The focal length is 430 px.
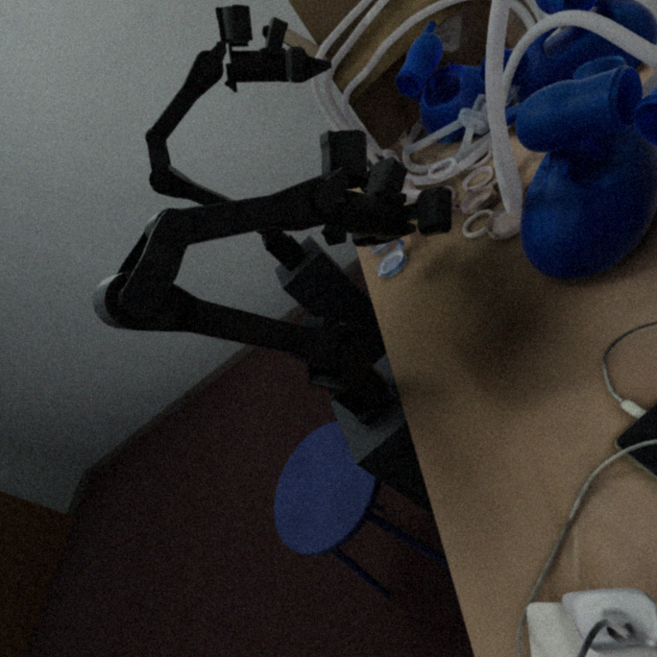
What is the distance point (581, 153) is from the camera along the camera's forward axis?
506mm

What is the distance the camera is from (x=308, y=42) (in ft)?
3.90

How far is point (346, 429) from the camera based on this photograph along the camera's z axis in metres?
0.66

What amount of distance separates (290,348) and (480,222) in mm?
422

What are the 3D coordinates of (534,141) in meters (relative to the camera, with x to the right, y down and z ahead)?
(0.232, -0.210, 0.486)

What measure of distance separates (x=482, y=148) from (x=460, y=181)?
7.0 cm

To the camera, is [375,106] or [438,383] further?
[375,106]

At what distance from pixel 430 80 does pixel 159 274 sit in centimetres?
77.8

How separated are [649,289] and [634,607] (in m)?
0.34

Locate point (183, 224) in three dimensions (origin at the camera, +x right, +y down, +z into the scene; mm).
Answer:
(-147, -106, 445)

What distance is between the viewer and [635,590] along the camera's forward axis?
262 millimetres

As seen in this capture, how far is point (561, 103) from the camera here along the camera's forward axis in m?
0.45

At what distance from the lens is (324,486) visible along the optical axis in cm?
102.0

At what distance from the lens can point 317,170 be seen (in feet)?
6.93

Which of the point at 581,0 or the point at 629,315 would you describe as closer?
the point at 629,315

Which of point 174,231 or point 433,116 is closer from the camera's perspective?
point 174,231

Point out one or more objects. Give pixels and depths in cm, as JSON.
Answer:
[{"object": "charging cable", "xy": [632, 633], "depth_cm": 24.1}, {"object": "white tube", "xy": [625, 41], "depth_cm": 47.0}]

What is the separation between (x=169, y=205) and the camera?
7.043ft
